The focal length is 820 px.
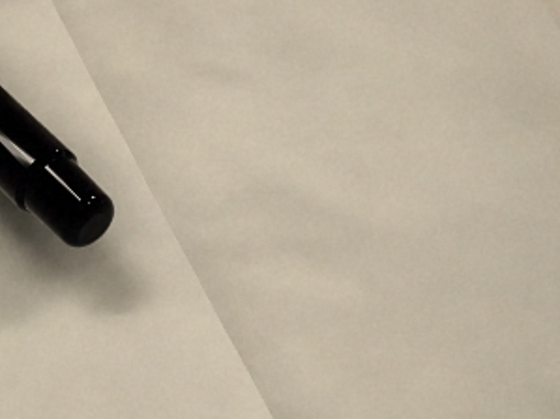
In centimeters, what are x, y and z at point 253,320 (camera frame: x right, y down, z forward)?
(-0.4, 1.9, 13.5)

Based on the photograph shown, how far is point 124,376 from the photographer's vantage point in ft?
0.383

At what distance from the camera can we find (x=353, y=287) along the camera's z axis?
0.144m

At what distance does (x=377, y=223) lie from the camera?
6.06 inches

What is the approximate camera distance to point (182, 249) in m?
0.141

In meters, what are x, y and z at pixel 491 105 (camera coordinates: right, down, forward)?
(0.044, -0.021, 0.183)

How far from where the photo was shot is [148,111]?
0.160 metres

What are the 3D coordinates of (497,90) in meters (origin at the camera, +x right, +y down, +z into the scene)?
(0.046, -0.025, 0.187)

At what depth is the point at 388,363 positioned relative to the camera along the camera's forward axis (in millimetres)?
136

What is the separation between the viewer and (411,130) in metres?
0.173

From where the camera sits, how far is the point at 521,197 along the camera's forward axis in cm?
16.7

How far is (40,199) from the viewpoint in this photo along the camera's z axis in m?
0.119
